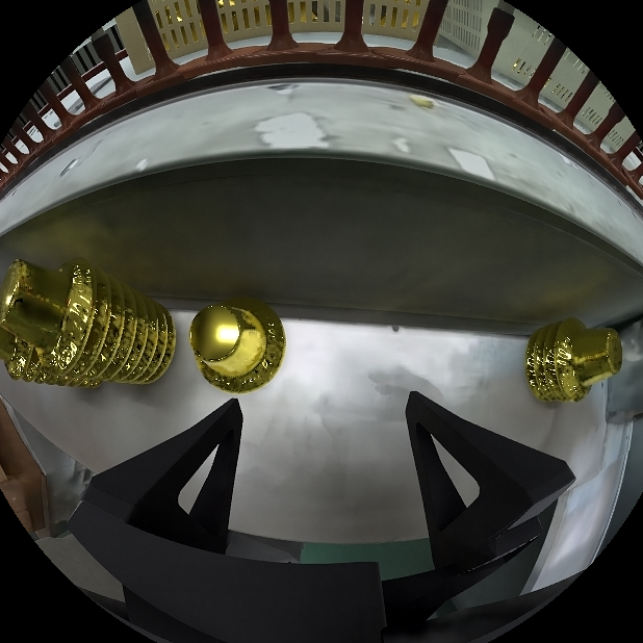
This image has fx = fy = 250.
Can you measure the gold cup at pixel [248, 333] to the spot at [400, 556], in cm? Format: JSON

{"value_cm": 117.8}

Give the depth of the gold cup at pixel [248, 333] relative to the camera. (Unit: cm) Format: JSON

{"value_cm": 20.5}

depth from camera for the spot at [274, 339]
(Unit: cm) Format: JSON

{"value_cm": 24.4}

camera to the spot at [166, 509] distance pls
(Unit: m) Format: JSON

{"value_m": 0.044}

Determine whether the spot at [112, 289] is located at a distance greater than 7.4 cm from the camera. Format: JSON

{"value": true}

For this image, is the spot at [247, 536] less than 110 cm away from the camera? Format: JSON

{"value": true}

